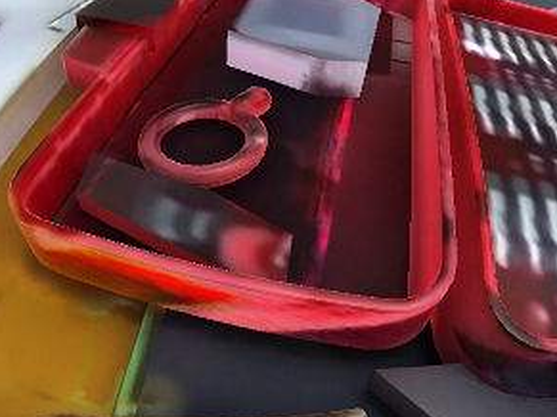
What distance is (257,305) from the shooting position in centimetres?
8.5

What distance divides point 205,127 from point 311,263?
0.178 feet

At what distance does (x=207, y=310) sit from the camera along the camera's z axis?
0.301ft

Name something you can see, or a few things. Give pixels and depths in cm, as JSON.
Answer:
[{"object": "red ring", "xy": [215, 175], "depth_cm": 11.5}, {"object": "small white box", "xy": [280, 31], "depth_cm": 14.5}]

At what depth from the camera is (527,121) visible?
0.435 feet

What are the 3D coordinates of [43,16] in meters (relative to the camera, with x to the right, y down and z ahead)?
(-0.094, -0.071, 0.156)

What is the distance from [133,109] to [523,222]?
0.116 meters

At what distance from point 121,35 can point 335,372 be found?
0.380 feet

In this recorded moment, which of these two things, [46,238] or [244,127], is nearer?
[46,238]

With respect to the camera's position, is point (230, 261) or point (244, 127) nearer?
point (230, 261)

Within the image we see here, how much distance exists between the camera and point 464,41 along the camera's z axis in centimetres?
16.4

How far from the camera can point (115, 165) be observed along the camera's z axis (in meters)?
0.113

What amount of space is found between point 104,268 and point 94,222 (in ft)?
0.078

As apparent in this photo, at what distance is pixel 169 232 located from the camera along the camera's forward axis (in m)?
0.101

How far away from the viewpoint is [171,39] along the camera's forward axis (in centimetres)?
15.5

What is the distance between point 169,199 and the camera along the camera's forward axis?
0.107 m

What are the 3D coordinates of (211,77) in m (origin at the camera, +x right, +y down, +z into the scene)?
(-0.023, -0.043, 0.151)
